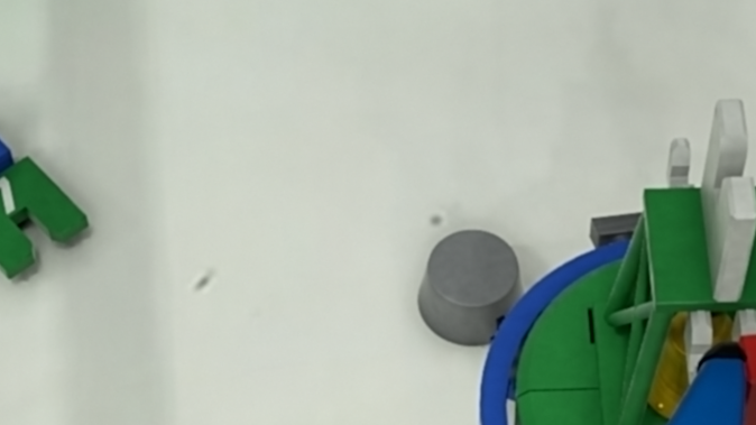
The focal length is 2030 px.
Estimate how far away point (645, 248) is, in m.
0.472
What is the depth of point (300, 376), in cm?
65.1
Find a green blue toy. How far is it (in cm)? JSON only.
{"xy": [14, 191], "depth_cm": 66.2}
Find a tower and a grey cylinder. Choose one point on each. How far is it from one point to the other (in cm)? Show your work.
Tower: at (738, 249), depth: about 43.4 cm
Grey cylinder: at (473, 279), depth: about 64.8 cm
Difference in the image plane: about 6.6 cm
Depth difference = 64.8 - 43.4 = 21.4 cm
Total distance = sqrt(difference in the image plane^2 + depth difference^2) = sqrt(6.6^2 + 21.4^2) = 22.4 cm
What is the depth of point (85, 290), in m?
0.662
